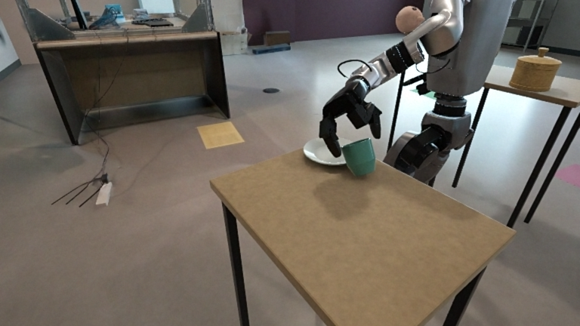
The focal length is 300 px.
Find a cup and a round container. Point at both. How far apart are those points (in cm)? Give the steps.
Cup: at (362, 156), depth ≈ 59.2 cm
Round container: at (530, 72), depth ≈ 110.2 cm
Gap in the image plane ≈ 80.2 cm
Depth gap = 110.2 - 59.2 = 51.0 cm
Distance = sqrt(gap in the image plane^2 + depth gap^2) = sqrt(80.2^2 + 51.0^2) = 95.0 cm
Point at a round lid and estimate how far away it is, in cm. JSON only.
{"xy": [538, 59], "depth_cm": 109.3}
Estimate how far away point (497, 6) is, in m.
0.748
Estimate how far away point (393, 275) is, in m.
0.417
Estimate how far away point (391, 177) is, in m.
0.628
